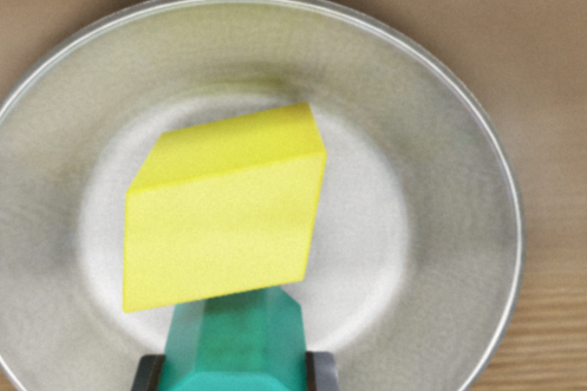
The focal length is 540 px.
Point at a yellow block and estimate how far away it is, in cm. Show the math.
Location: (263, 206)
Edge pixels: (125, 224), (320, 187)
Size in pixels = sqrt((320 - 125)**2 + (224 - 187)**2) = 198 px
True size ~ 3.8 cm
Depth = focal length * true size / size in pixels = 540 * 3.8 / 198 = 10.4 cm
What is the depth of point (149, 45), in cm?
11.5
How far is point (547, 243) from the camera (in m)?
0.15
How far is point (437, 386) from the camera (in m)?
0.15
